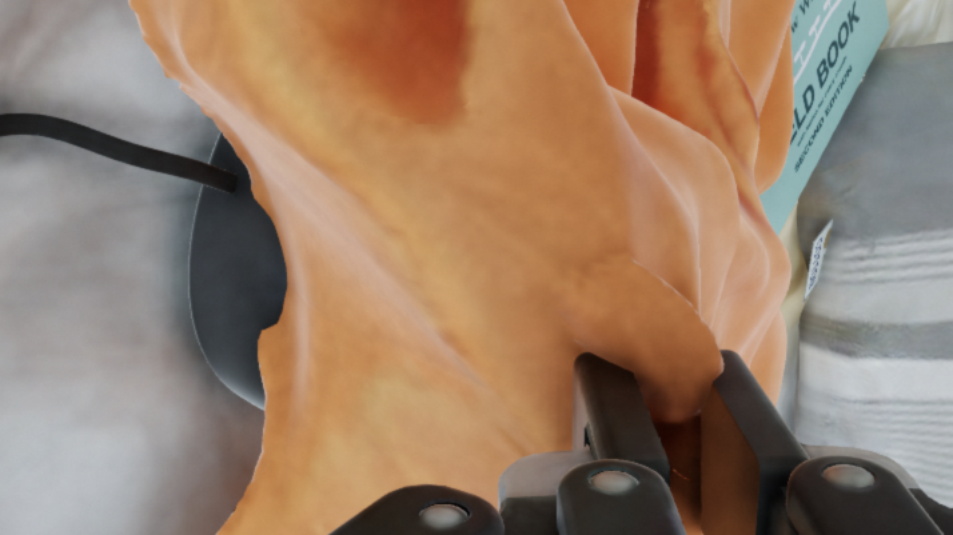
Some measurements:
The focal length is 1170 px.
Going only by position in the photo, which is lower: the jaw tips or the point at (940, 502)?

The point at (940, 502) is lower in the photo.

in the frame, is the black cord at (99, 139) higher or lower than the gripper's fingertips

In the frame, the black cord at (99, 139) appears higher than the gripper's fingertips.

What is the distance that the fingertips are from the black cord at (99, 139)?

I'd put it at 12.9 centimetres.

